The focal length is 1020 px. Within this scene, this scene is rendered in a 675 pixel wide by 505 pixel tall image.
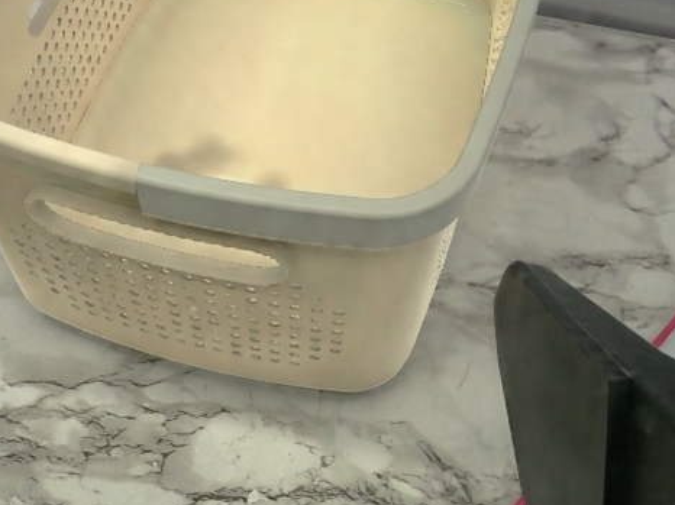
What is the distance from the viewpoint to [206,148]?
0.656 metres

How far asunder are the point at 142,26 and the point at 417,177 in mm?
225

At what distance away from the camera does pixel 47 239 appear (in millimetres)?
486

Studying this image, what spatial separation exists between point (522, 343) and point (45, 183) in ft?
1.112

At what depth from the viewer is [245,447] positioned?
54.6 centimetres

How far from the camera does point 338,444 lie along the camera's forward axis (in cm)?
54.9

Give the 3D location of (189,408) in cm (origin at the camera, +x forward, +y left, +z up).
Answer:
(55.8, 8.2, -8.6)

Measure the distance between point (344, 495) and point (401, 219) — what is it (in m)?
0.200

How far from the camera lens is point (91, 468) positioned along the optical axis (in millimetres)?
537

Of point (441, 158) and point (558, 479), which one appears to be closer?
point (558, 479)

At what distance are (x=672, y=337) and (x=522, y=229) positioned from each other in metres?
0.121

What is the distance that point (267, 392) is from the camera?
0.565m

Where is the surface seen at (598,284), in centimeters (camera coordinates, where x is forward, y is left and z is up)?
(61.3, -15.7, -1.9)

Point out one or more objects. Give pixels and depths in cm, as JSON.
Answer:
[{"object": "cream laundry basket", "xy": [231, 209], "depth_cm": 39.9}]

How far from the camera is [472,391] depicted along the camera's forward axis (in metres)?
0.570

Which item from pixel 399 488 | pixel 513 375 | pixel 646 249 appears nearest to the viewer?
pixel 513 375

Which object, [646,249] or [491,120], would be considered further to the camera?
[646,249]

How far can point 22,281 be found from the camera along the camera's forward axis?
55.0cm
